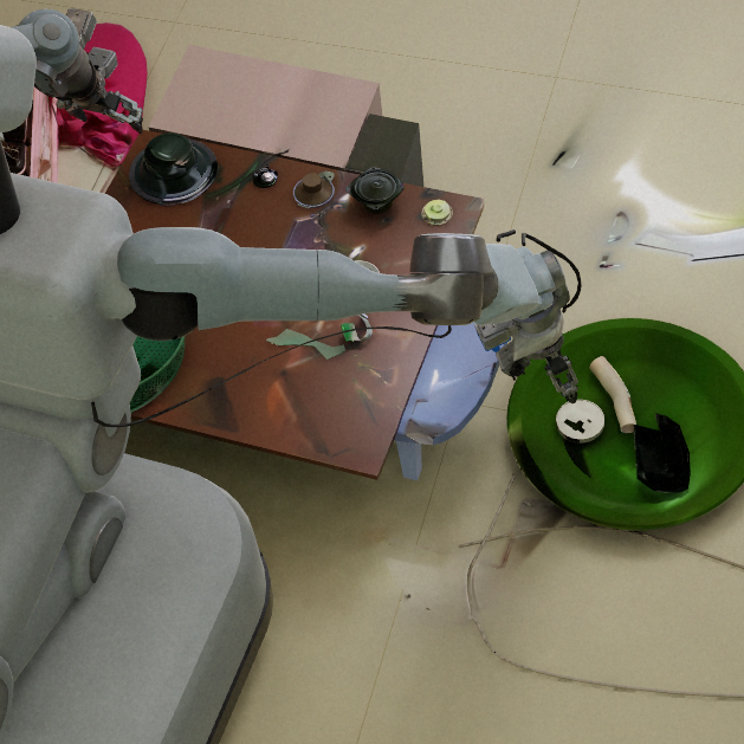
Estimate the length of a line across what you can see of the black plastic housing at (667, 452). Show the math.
True size ≈ 8.9 cm
Edges: (635, 455), (689, 451)
Apparent size = √((689 − 635)² + (455 − 451)²) = 54 px
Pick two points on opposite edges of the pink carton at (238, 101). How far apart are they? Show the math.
True size ≈ 37.8 cm
Edges: (168, 87), (363, 127)
Apparent size = √((363 − 168)² + (127 − 87)²) = 199 px
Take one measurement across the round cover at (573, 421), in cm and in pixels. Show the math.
True size ≈ 8.1 cm
Edges: (555, 421), (604, 421)
Apparent size = 604 − 555 = 49 px
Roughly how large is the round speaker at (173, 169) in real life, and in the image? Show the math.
True size ≈ 12.3 cm
Edges: (160, 204), (186, 138)
Apparent size = √((186 − 160)² + (204 − 138)²) = 71 px
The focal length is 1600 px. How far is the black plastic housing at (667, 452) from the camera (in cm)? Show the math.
Distance = focal length × true size ÷ apparent size = 1600 × 8.9 ÷ 54 = 263.7 cm
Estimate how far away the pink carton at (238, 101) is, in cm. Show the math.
Distance = focal length × true size ÷ apparent size = 1600 × 37.8 ÷ 199 = 303.9 cm
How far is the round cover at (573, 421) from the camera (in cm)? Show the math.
Distance = focal length × true size ÷ apparent size = 1600 × 8.1 ÷ 49 = 264.5 cm
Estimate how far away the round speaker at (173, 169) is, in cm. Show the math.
Distance = focal length × true size ÷ apparent size = 1600 × 12.3 ÷ 71 = 277.2 cm
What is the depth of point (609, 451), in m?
2.654
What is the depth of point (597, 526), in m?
2.571
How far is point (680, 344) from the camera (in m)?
2.729
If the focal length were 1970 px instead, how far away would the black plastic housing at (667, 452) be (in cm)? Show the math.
Distance = focal length × true size ÷ apparent size = 1970 × 8.9 ÷ 54 = 324.7 cm
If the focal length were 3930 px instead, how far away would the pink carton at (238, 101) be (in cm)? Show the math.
Distance = focal length × true size ÷ apparent size = 3930 × 37.8 ÷ 199 = 746.5 cm
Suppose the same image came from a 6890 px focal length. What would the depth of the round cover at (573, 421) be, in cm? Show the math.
Distance = focal length × true size ÷ apparent size = 6890 × 8.1 ÷ 49 = 1139.0 cm
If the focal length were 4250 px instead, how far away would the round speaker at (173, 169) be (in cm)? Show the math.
Distance = focal length × true size ÷ apparent size = 4250 × 12.3 ÷ 71 = 736.3 cm
